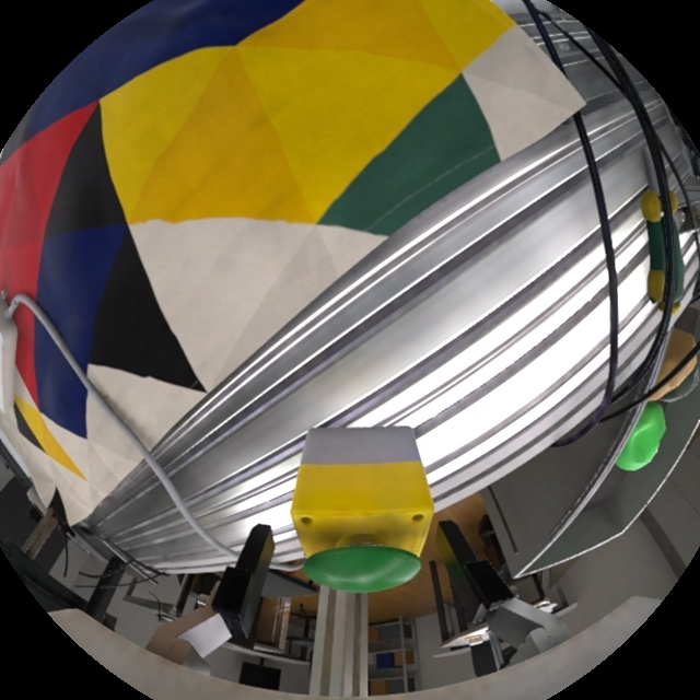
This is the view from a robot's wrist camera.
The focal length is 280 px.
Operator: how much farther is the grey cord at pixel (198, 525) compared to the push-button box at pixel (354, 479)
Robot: 6.7 cm.
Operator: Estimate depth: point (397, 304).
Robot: 15.5 cm.
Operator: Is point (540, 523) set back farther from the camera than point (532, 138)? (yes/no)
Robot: Yes.
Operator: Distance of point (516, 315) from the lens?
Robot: 14.5 cm.
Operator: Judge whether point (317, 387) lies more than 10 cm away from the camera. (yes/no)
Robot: Yes.
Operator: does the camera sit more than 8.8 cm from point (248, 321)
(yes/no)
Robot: Yes.
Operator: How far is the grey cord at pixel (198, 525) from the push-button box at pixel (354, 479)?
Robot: 19.2 cm.
